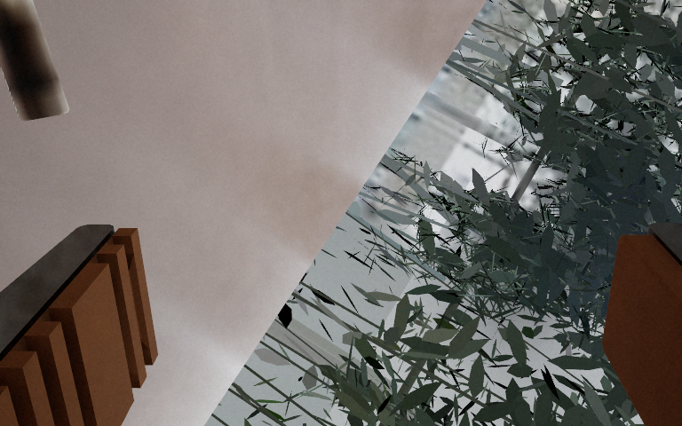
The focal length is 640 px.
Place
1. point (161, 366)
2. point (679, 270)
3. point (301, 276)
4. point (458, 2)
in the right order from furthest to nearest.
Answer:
point (301, 276) → point (458, 2) → point (161, 366) → point (679, 270)

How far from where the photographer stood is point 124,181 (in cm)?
35.2

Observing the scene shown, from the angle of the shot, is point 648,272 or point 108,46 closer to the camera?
point 648,272

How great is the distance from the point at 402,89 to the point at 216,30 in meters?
0.598

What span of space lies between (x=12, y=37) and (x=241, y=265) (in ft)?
1.936

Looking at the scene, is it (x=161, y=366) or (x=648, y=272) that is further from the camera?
(x=161, y=366)

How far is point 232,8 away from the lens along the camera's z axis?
13.96 inches

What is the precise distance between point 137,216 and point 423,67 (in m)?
0.673

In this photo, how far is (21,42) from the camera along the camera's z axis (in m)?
0.081

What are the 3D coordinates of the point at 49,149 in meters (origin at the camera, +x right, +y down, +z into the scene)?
(-0.126, -0.028, 0.278)

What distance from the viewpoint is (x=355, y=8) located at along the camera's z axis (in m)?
0.543

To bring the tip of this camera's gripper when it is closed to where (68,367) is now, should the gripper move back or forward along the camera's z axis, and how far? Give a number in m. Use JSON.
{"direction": "back", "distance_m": 0.018}

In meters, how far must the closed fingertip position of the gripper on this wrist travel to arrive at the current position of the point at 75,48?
0.231

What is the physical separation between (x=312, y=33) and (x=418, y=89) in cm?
58.5

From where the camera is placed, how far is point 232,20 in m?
0.362

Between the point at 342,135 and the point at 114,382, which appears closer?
the point at 114,382

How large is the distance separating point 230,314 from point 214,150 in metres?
0.336

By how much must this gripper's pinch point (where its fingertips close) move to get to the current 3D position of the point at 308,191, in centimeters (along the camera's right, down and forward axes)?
(-4.2, -3.4, 67.7)

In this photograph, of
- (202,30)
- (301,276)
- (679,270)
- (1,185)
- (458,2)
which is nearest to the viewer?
(679,270)

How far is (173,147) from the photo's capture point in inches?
15.05

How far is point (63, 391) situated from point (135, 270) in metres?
0.018

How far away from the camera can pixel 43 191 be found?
291 millimetres

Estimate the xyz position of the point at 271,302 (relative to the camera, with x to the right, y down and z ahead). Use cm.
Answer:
(-9.9, 12.6, 90.8)

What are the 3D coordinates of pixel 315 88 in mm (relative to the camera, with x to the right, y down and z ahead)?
(-22, -109, 563)

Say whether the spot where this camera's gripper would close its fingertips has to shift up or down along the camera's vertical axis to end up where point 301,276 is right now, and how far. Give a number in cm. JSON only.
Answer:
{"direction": "down", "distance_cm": 9.2}

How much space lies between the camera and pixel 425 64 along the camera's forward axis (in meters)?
0.981

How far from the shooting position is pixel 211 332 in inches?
27.57
